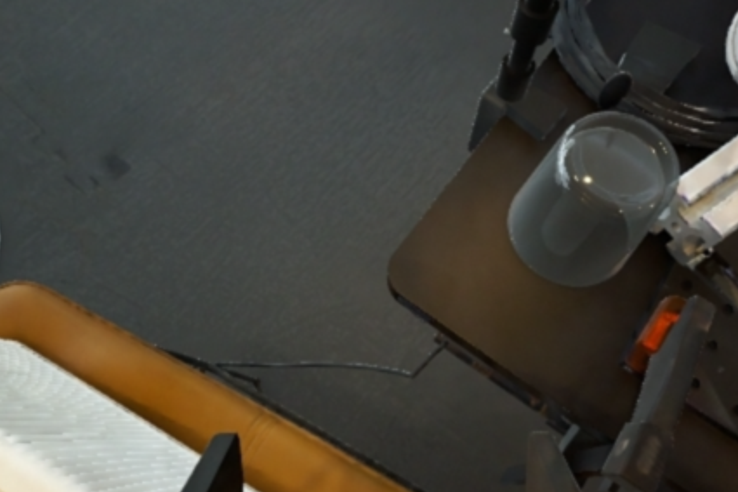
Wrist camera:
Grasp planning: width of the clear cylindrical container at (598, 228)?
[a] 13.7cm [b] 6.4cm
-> [b]
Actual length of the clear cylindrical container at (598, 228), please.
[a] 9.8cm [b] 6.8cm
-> [a]
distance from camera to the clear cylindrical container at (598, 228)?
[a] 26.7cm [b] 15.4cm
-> [a]
